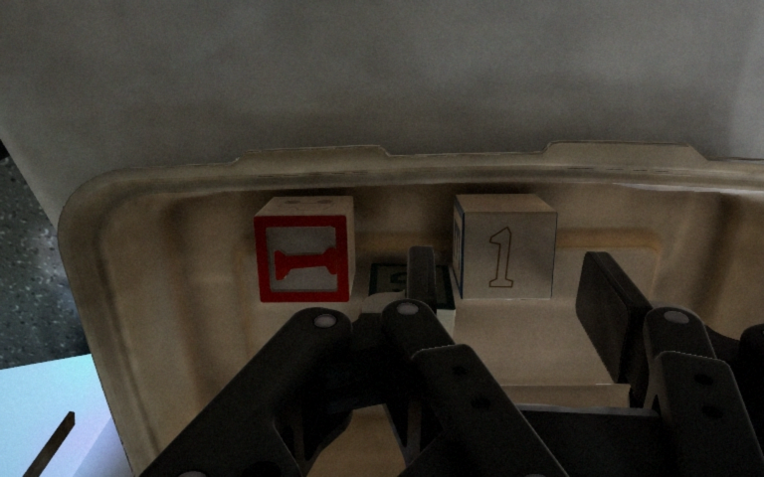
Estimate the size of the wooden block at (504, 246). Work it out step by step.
Actual size: about 3.6 cm
Opposite edges: (452, 246), (554, 246)
Size in the image = 554 - 452 = 102 px
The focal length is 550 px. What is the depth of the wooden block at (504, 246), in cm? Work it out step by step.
Distance = focal length * actual size / size in the image = 550 * 3.6 / 102 = 19.4 cm
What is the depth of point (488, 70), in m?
0.186
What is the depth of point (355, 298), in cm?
22.0
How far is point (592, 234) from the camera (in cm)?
20.9
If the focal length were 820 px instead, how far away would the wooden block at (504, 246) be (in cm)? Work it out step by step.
Distance = focal length * actual size / size in the image = 820 * 3.6 / 102 = 28.9 cm
